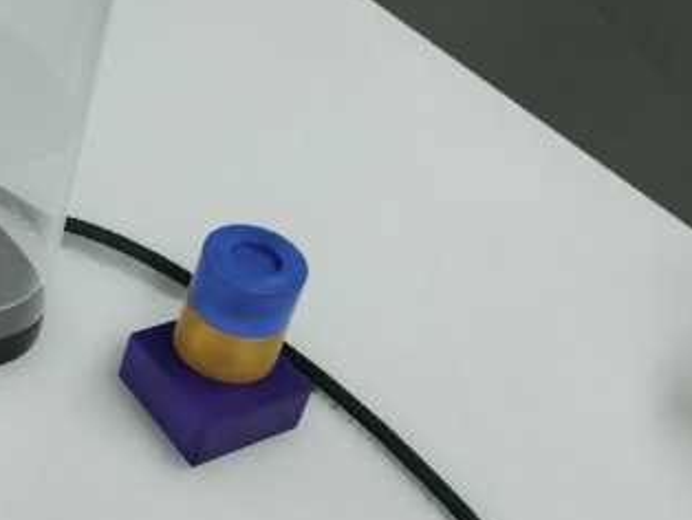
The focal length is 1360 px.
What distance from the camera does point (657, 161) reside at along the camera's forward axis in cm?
149.0

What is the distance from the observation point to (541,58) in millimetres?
1460

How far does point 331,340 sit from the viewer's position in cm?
58.4

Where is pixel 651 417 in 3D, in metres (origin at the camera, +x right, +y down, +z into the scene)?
(0.135, 0.070, 0.613)

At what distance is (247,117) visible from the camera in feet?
2.308

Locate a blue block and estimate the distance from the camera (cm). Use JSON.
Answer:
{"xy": [256, 263], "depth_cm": 50.0}

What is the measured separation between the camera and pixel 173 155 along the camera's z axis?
655mm

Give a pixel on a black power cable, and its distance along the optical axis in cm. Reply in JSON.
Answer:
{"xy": [446, 494], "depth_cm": 52.3}

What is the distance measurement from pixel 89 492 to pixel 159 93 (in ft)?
0.909

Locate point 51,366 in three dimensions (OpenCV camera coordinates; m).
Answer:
(-0.114, 0.041, 0.517)

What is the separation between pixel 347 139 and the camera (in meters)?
0.717

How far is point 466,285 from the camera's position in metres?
0.648

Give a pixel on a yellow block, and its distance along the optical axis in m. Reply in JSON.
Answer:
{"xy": [239, 355], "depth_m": 0.498}

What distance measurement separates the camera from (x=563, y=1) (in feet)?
4.662

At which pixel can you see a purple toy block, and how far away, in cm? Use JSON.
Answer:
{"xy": [175, 399], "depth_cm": 49.7}

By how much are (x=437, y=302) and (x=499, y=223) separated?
0.288 feet

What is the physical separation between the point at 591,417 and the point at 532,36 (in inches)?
35.72

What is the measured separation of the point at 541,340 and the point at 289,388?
0.531ft
